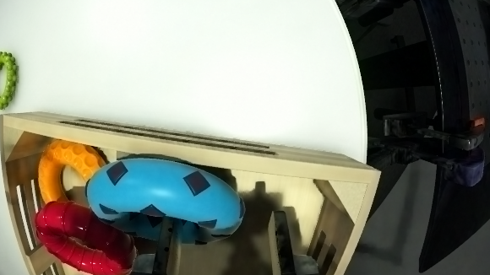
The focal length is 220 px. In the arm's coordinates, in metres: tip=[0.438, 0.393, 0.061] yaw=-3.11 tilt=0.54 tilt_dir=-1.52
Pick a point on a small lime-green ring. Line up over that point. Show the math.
Small lime-green ring: at (10, 67)
Going straight down, the gripper lands at: (225, 200)
Offset right in the picture ~ -0.228 m
Offset up in the picture ~ 0.113 m
Picture right, in the arm's axes = (cos(yaw), sin(yaw)) = (cos(-3.11), sin(-3.11)) = (-1.000, -0.032)
Picture up, in the arm's axes = (-sin(yaw), cos(yaw)) = (0.032, -1.000)
Move = offset right * picture right + offset up * picture up = -0.228 * (-1.000, -0.032) + 0.113 * (0.032, -1.000) = (0.232, -0.106) m
Target = tip + move = (0.438, 0.393) + (0.232, -0.106) = (0.670, 0.287) m
Length of the move = sqrt(0.232**2 + (-0.106)**2) = 0.255 m
Lined up before the move (within 0.02 m)? 0.255 >= 0.02, so no
